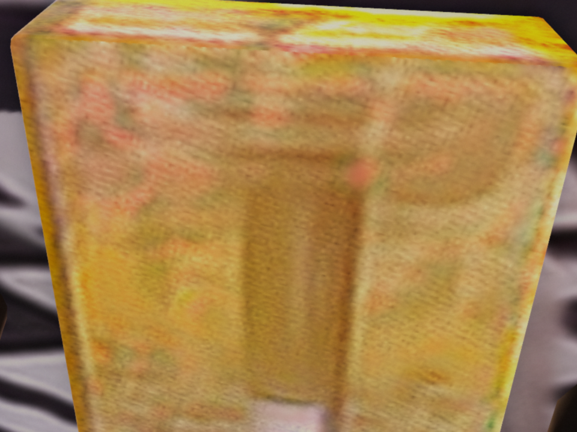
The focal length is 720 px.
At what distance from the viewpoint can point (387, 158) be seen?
10.4 cm

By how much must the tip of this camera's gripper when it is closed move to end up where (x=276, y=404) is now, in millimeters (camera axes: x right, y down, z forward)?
(-1, 5, 1)

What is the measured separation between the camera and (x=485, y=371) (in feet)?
0.41

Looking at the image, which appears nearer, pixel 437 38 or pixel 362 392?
pixel 437 38

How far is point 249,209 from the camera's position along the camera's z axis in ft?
0.36

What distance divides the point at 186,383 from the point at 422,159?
0.193 ft

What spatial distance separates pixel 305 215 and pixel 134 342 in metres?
0.04

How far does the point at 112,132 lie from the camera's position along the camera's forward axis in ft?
0.34

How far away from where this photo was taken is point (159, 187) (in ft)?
0.35

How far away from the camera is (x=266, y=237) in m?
0.11

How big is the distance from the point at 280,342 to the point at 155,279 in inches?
0.93

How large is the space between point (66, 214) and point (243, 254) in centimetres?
2.8

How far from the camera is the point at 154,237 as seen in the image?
0.11m

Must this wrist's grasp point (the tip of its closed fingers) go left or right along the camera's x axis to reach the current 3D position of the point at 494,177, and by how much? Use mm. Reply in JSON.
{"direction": "right", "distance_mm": 31}

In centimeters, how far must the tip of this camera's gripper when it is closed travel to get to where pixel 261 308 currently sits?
1.7

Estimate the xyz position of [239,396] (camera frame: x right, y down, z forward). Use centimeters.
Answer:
(-0.9, 3.2, 13.0)

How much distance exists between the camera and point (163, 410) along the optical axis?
0.433 feet

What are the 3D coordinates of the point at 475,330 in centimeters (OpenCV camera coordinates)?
(3.1, 1.9, 12.0)

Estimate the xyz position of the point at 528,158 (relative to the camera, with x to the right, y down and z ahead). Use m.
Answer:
(0.034, -0.008, 0.103)

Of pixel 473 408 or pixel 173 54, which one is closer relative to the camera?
pixel 173 54

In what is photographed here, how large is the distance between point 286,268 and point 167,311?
22mm

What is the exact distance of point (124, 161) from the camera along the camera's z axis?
0.347ft

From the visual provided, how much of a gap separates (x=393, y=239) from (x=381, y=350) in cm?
2.2
